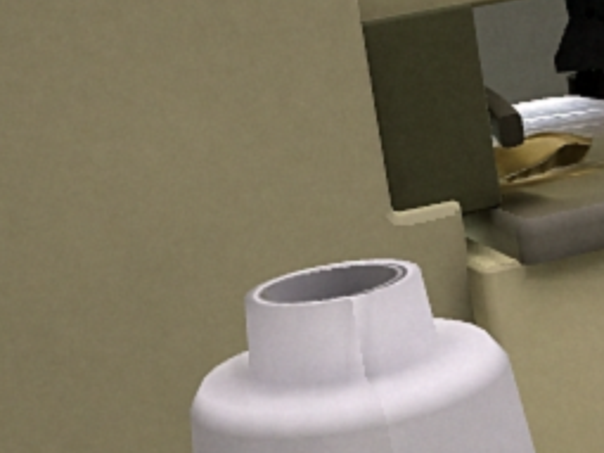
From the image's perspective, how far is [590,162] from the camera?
0.44 m

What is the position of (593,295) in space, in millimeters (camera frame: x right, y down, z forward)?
(73, 17, 383)

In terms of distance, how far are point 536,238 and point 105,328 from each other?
10.7 centimetres

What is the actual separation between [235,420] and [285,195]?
0.597 ft

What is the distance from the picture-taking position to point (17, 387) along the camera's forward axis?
367 millimetres

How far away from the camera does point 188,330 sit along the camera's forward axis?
374mm

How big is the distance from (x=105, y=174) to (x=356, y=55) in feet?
0.22

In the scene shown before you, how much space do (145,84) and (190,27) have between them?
1.7 cm

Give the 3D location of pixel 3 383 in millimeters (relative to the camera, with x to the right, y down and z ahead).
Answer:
(-71, 37, 366)

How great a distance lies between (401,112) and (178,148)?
0.188 ft

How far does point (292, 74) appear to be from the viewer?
371 mm

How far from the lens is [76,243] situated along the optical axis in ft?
1.20

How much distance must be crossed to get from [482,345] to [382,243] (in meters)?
0.18

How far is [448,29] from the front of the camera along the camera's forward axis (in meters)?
0.38

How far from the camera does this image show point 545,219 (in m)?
0.37

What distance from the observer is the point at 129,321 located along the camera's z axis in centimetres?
37.0

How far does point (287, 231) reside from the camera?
37.6 centimetres

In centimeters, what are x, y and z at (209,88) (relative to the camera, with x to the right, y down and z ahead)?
(-2.2, -3.3, 36.7)
